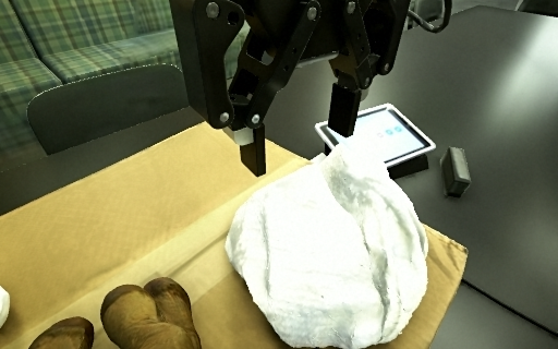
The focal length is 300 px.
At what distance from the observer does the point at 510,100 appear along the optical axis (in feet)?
3.636

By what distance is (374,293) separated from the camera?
0.215 m

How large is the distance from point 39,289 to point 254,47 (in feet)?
0.811

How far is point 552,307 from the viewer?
20.25 inches

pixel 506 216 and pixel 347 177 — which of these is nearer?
pixel 347 177

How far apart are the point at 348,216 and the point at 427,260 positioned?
90mm

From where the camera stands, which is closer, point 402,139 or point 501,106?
point 402,139

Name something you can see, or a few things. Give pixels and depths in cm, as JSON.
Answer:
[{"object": "white towel", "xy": [298, 249], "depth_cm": 22.6}, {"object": "small dark block", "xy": [451, 179], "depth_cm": 70.7}]

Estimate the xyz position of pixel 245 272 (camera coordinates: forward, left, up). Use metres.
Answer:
(0.227, 0.025, -0.073)

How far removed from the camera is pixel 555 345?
468 mm

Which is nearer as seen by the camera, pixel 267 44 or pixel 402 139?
pixel 267 44

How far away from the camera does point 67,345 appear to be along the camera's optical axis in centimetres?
17.6

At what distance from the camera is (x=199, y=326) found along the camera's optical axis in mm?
221

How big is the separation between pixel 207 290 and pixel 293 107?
867 millimetres

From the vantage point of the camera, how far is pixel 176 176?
0.340m

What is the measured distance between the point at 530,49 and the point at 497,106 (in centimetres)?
81.8

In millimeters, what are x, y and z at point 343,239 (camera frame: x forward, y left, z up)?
(233, -49, -49)

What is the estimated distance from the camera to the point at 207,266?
0.257 metres
